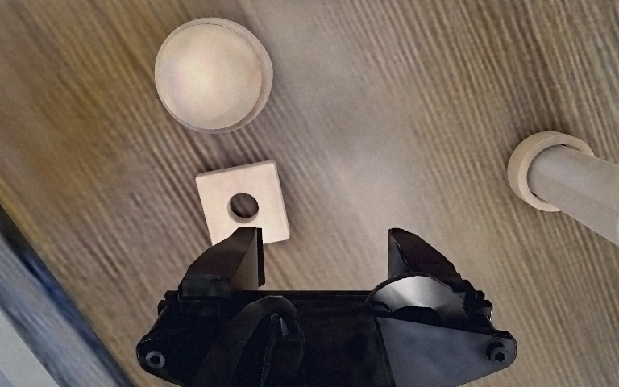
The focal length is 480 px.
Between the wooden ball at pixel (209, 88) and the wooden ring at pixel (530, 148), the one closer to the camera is the wooden ball.
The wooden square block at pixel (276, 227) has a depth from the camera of 26.3 cm.
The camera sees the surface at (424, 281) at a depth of 13.1 cm.
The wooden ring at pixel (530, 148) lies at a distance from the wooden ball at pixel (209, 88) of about 16.6 cm.
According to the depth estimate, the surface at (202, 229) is 27.4 cm from the camera.
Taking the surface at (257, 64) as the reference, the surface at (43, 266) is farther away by 9.2 cm.
